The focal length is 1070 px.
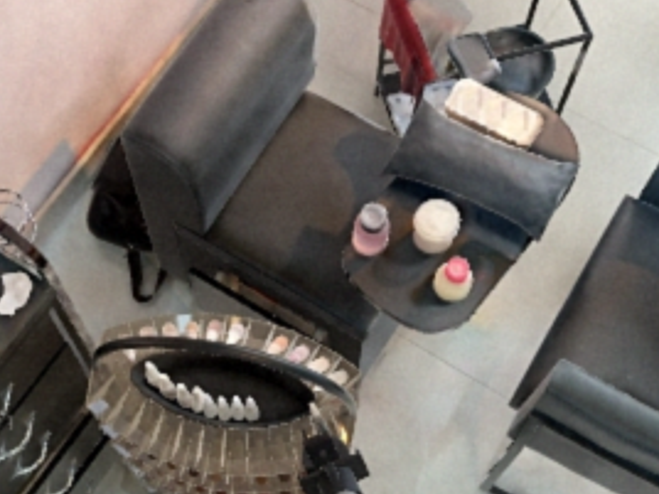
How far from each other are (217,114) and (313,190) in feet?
1.065

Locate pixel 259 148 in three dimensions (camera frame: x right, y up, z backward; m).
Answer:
(-0.147, 0.206, -2.261)

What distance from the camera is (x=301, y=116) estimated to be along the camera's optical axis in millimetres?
2343

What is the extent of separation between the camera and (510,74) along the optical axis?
278.6 cm

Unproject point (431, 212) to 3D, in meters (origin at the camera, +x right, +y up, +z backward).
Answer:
(0.179, 0.060, -1.938)

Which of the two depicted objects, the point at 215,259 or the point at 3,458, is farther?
the point at 215,259

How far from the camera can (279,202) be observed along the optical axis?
2.254 m

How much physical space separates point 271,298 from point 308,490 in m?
0.751

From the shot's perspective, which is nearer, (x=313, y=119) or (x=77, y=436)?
(x=77, y=436)

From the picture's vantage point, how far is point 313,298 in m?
2.165

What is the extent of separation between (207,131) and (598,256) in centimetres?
80.9

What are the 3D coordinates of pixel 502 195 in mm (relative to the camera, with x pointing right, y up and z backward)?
(305, 90, -1957)

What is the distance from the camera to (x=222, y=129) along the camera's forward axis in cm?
203.9

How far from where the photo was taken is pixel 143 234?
2558 mm

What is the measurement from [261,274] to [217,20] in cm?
50.9

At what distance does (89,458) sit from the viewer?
7.088 ft

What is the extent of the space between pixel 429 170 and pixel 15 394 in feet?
2.737

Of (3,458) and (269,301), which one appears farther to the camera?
(269,301)

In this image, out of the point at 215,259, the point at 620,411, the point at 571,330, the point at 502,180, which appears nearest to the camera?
the point at 620,411

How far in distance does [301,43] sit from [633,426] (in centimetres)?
96.7

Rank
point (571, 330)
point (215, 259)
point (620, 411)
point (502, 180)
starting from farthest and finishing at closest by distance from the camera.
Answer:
point (215, 259), point (571, 330), point (502, 180), point (620, 411)

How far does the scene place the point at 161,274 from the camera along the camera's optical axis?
2.623m

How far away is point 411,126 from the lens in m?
2.026
